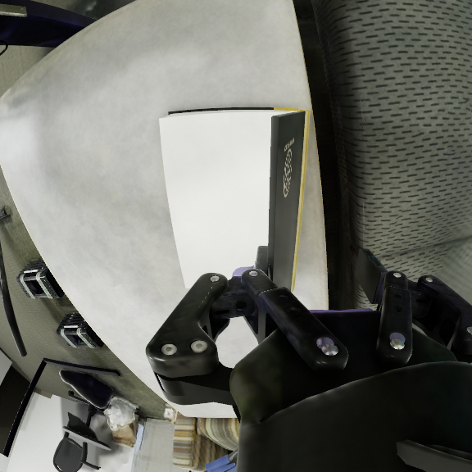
Measure how far point 220,351 is from the gripper's fingertips. (in centimetres)
Answer: roughly 43 centimetres
Before grasping point 447,35, should you move the gripper right? Return a boolean.
Answer: true
wrist view, fingers at point 447,35, up or down?
Answer: up
